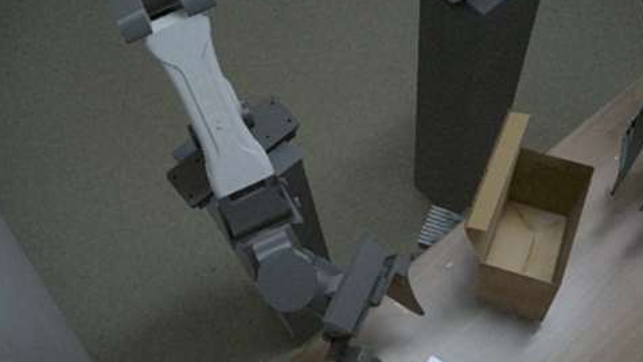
Operator: Depth estimate for the cardboard packing box located at (530, 265), please. In m, please. Format: JSON
Robot: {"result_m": 0.97}
Operator: Depth estimate for the spot at (90, 248), please. In m, please. Format: JSON
Robot: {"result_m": 2.00}
Operator: Depth estimate for the spot at (565, 78), please. In m, please. Format: JSON
Robot: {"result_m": 2.06}
Operator: Depth estimate for the spot at (583, 181), please. In m, please. Format: JSON
Robot: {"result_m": 0.89}
Operator: Depth estimate for the spot at (408, 94), please. In m, please. Format: JSON
Robot: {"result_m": 2.09}
Operator: Depth estimate for the spot at (404, 65), please. In m, please. Format: JSON
Robot: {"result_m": 2.14}
